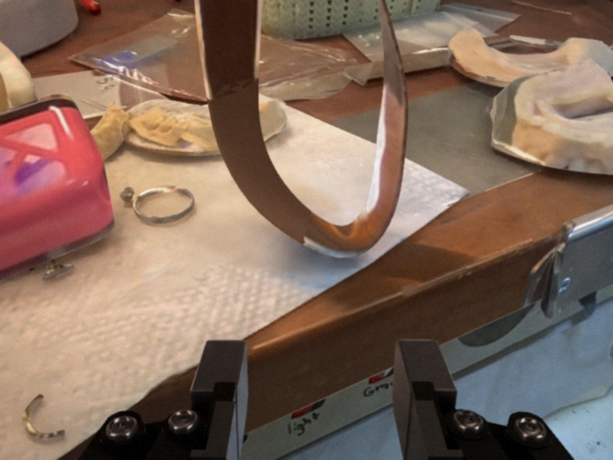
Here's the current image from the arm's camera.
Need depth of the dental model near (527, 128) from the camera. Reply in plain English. The distance between the camera and the dental model near (527, 128) comes out to 0.248 m.
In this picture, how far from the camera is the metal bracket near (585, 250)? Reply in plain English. The z-distance from the camera to the metal bracket near (585, 250) is 0.233 m.
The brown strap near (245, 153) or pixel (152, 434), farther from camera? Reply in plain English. In this photo, of the brown strap near (245, 153) and pixel (152, 434), the more distant one is the brown strap near (245, 153).
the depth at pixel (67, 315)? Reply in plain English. Pixel (67, 315) is at a depth of 0.187 m.
